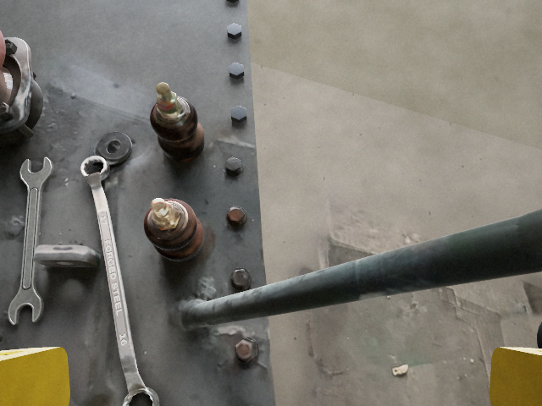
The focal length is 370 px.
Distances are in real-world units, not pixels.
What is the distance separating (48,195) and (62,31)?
0.759 feet

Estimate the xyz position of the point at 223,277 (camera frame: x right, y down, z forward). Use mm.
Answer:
(-48, 76, 381)

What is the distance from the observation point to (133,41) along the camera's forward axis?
48.4 cm

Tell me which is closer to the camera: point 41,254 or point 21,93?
point 41,254

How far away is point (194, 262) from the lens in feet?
1.266

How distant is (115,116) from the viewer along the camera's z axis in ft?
1.461

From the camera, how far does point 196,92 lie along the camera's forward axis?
1.501 ft

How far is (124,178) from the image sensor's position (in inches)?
16.45

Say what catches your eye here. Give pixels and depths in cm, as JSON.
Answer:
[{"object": "silver open end wrench", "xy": [27, 279], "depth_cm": 37.4}, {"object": "small brown bushing", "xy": [184, 145], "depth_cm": 39.7}, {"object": "silver ring spanner", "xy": [138, 387], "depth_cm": 33.5}, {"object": "grey metal lug", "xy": [86, 260], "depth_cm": 35.8}, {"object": "long grey pipe", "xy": [431, 268], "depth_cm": 16.5}]

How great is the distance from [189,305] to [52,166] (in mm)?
223

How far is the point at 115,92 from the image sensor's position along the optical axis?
17.98 inches

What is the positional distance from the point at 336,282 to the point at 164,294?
0.733 feet

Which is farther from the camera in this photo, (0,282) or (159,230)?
(0,282)

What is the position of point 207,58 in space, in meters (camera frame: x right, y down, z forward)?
(-0.080, -0.183, 0.475)

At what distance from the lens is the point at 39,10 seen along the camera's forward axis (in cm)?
50.0

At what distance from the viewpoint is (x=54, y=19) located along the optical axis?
495 mm

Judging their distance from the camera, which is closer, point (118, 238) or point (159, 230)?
point (159, 230)

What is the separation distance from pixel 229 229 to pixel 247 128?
12.5 centimetres
